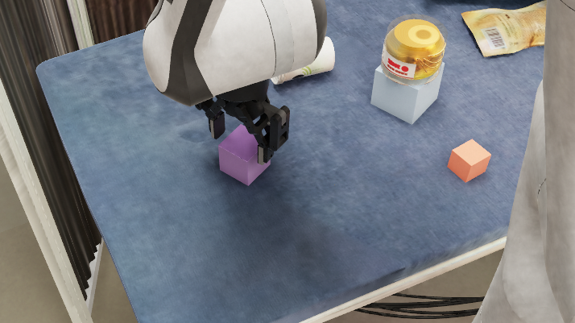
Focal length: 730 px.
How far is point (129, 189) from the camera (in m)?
1.013
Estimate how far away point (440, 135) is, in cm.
103.0
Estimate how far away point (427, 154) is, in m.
1.011
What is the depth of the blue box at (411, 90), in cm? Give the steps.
Real size ~ 10.1 cm
Edges: (373, 85), (438, 94)
Apparent size = sqrt((438 - 373)**2 + (94 - 85)**2) = 66 px
Distance = focal length * real size / apparent size = 730 * 10.1 / 66 = 111.7 cm
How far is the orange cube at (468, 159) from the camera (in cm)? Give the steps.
Real size ~ 4.8 cm
Edges: (456, 174), (480, 146)
Apparent size = sqrt((480 - 456)**2 + (174 - 146)**2) = 37 px
Distance = focal length * real size / apparent size = 730 * 4.8 / 37 = 94.7 cm
